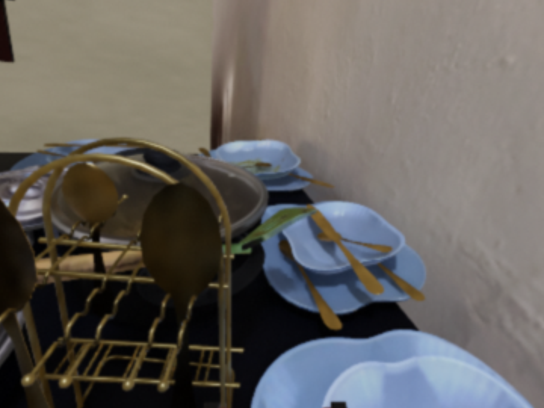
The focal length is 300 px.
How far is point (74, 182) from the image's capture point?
192mm

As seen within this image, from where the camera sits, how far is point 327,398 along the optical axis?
8.77 inches

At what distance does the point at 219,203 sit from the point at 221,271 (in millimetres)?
36

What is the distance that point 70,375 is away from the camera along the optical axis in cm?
11.8

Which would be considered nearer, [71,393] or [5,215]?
[5,215]

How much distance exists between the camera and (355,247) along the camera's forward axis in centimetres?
46.7

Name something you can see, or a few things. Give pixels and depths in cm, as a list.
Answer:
- gold utensil [331, 324]: 32.2 cm
- large gold spoon [8, 277]: 13.9 cm
- gold cutlery rack [74, 378]: 20.3 cm

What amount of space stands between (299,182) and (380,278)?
12.42 inches

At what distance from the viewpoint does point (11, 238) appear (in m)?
0.13

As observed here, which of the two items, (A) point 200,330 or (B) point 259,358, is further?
(A) point 200,330

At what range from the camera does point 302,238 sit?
0.49m

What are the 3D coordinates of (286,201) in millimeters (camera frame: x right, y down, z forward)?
(36, -10, 611)

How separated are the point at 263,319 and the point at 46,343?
20.5 cm

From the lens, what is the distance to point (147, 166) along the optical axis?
135mm

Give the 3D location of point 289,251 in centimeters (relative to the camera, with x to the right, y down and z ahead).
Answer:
(3.1, 6.6, 45.3)

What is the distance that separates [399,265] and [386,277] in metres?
0.04

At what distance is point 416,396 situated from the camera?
255 millimetres
